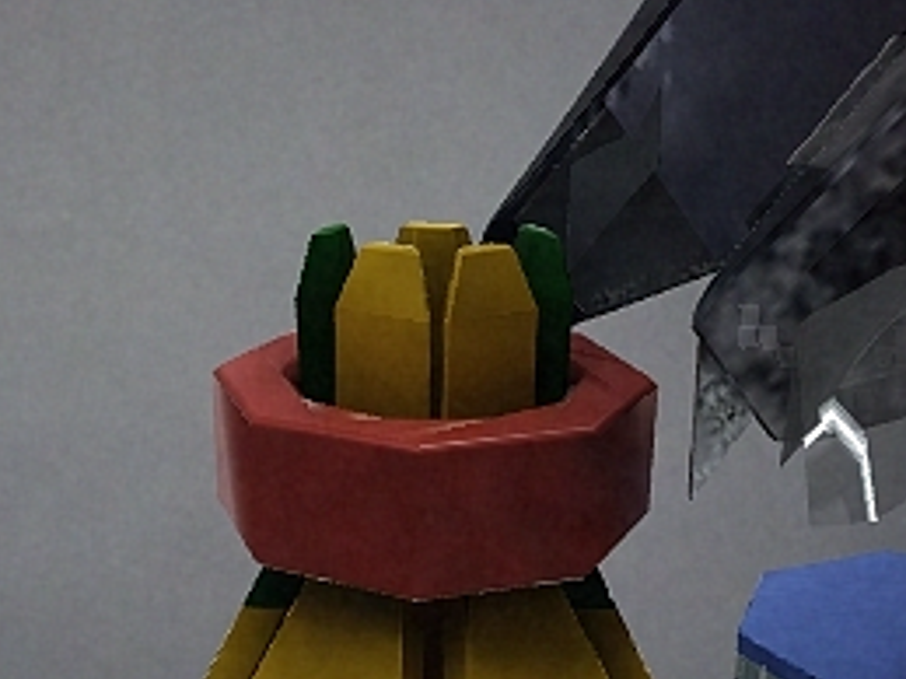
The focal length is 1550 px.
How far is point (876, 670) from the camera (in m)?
0.241
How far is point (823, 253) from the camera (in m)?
0.078
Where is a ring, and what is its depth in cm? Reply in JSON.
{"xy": [411, 516], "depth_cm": 8.9}
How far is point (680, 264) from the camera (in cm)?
12.5
